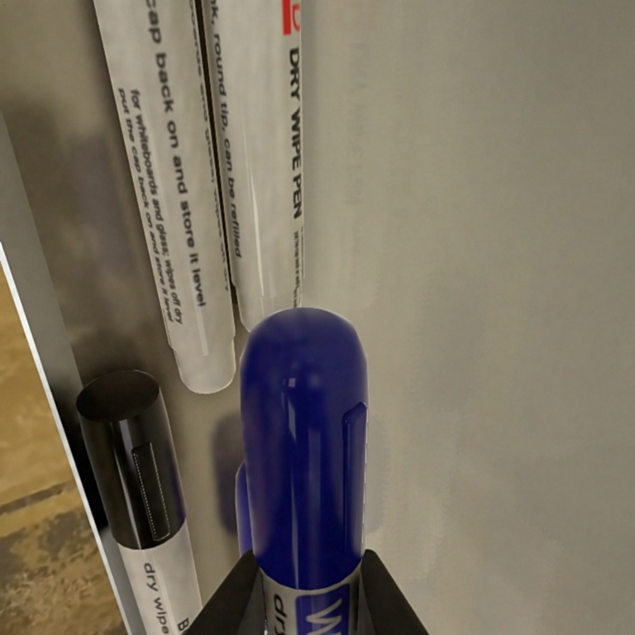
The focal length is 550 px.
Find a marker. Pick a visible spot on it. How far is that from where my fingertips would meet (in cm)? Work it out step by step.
Where the fingertips would meet: pixel (310, 575), depth ≈ 10.3 cm
Marker: pixel (251, 133), depth ≈ 10.2 cm
Forward = object depth - fingertip depth = 10.2 - 10.3 = -0.1 cm
Right of the fingertips ≈ -1.1 cm
Down from the fingertips ≈ -8.2 cm
Straight-line distance = √(forward² + right² + down²) = √((-0.1)² + (-1.1)² + (-8.2)²) = 8.3 cm
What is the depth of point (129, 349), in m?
0.128
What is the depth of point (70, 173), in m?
0.104
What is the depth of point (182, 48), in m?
0.089
